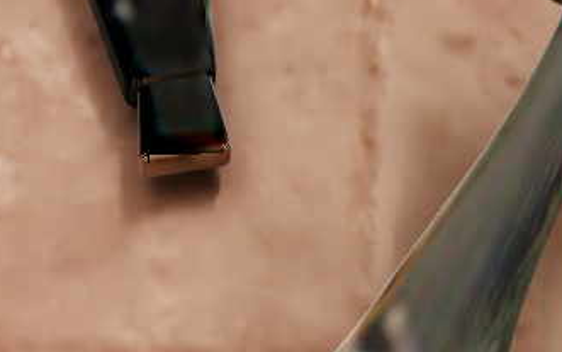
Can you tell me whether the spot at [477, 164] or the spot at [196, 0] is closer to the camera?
the spot at [477, 164]
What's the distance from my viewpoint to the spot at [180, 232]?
155 millimetres
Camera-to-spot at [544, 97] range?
128 millimetres
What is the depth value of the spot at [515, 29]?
177 millimetres
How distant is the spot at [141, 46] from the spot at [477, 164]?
53 millimetres
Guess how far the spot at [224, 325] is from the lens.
150 millimetres
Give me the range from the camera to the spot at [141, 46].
159 millimetres
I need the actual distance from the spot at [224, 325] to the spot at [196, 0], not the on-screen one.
44 millimetres
